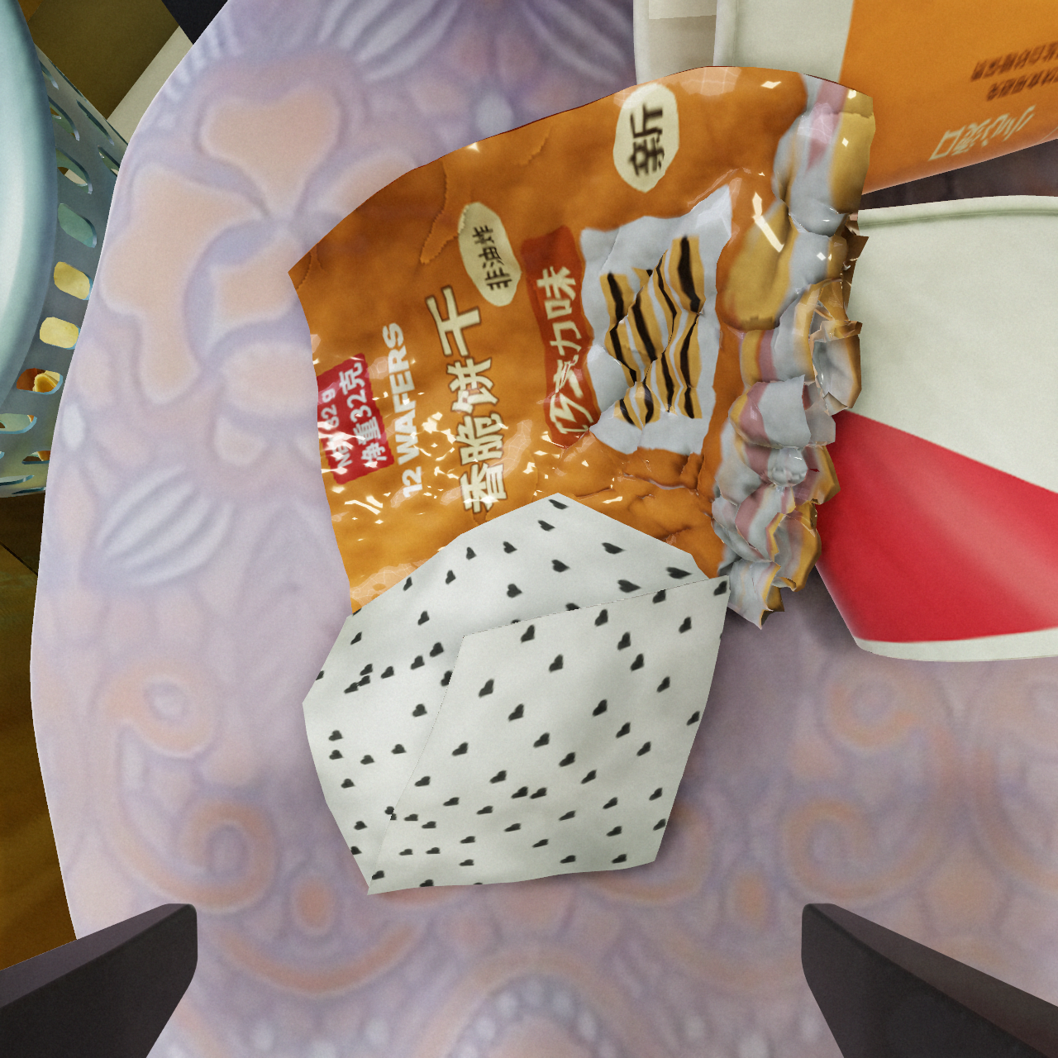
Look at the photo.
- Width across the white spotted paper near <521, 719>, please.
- 0.086 m.
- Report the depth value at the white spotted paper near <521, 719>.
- 0.096 m.
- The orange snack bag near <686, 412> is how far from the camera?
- 0.094 m.
